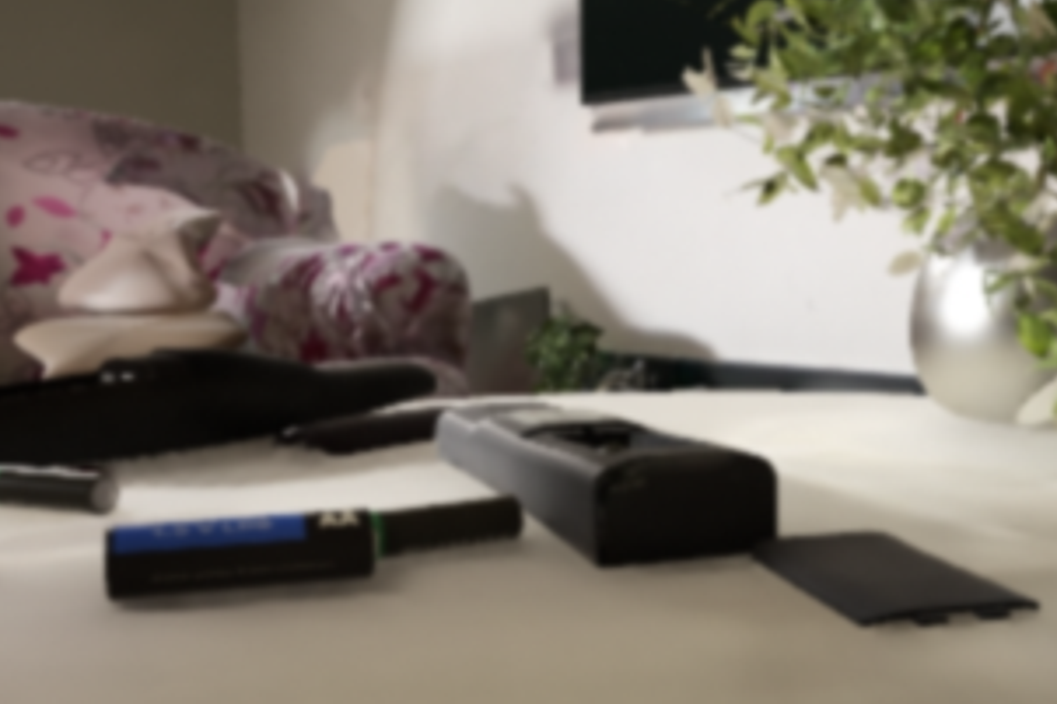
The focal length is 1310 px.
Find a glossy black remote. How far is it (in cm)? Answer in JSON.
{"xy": [190, 404], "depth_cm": 42.1}
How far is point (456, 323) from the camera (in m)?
2.026
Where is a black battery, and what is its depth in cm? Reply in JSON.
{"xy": [155, 572], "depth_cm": 24.2}
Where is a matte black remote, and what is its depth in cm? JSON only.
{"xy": [642, 502], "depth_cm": 26.8}
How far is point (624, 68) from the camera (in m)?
2.263
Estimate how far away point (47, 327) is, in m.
2.036
